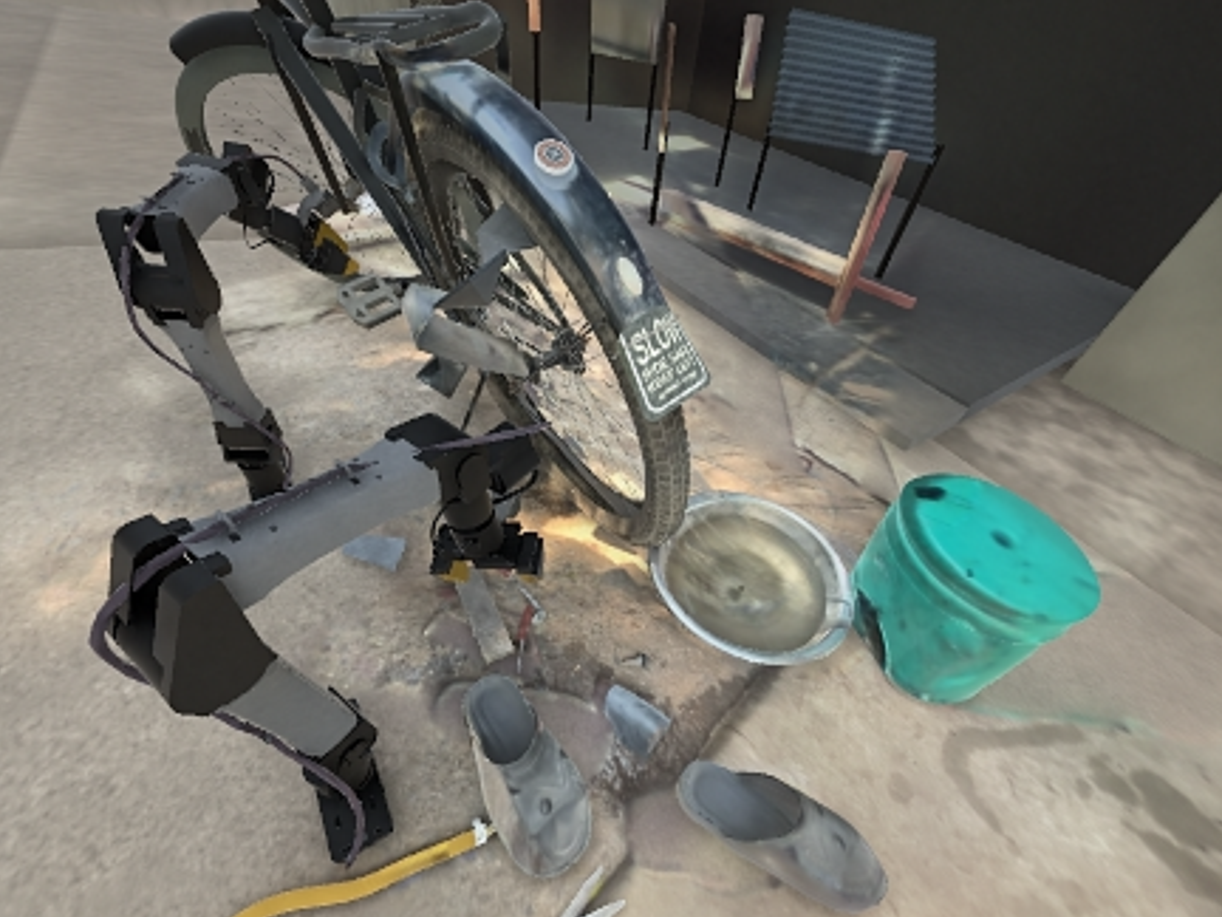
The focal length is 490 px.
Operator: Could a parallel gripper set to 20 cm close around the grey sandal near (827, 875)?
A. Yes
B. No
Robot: A.
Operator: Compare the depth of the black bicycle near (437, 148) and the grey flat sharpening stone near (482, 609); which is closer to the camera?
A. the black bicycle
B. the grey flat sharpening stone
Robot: A.
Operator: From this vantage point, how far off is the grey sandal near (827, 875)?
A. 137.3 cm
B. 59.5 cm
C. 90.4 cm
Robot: B.
